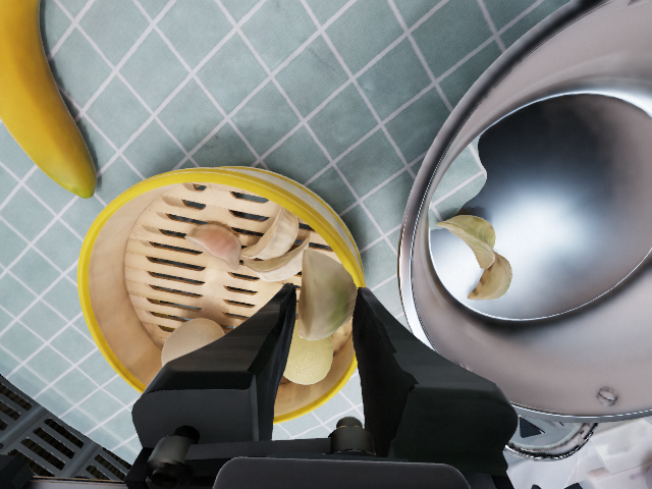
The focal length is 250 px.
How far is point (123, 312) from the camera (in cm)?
22.2
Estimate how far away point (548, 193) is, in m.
0.206
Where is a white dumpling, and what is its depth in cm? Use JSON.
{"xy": [284, 262], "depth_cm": 18.7}
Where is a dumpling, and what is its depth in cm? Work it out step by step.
Position in the image: (327, 303)
Opposite edges: (324, 338), (331, 257)
Span in the image = √((331 - 324)² + (338 - 257)²) = 81 px
True span ≈ 3.6 cm
Depth = focal length × true span / span in the image = 250 × 3.6 / 81 = 11.1 cm
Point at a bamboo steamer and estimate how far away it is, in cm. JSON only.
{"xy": [136, 217], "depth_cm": 20.1}
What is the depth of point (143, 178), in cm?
22.1
